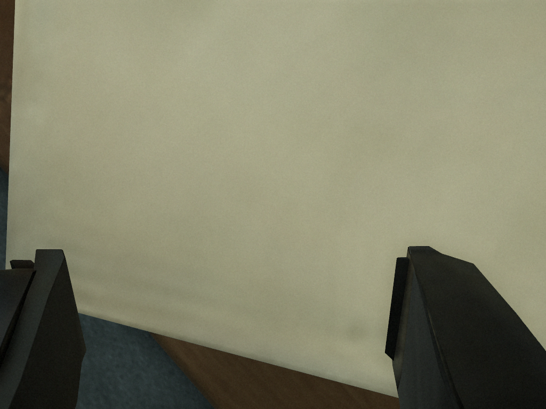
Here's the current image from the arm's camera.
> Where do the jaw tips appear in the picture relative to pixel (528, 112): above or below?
below
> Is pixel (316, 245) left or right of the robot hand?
right
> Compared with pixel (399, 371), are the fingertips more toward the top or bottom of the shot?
top
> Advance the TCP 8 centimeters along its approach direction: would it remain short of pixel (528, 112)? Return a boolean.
false
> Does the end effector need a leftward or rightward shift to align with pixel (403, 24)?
right
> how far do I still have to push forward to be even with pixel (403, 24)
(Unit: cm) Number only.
5.8
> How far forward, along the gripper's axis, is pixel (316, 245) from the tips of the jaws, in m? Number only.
0.043
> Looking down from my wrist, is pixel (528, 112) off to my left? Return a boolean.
false
